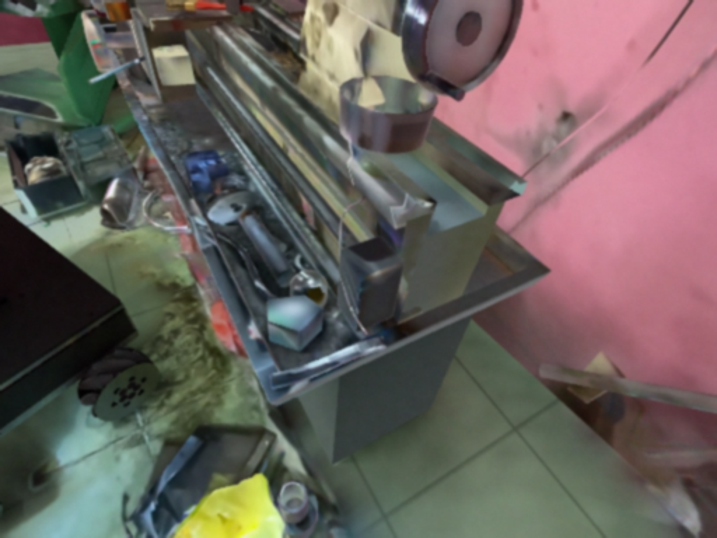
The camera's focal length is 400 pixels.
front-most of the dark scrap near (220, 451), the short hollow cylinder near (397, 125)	the short hollow cylinder
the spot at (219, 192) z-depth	29.0 in
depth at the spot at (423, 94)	17.2 in
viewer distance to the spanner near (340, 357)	18.9 in
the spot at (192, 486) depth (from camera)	32.6 in
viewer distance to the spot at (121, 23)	37.6 in
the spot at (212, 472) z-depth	33.5 in
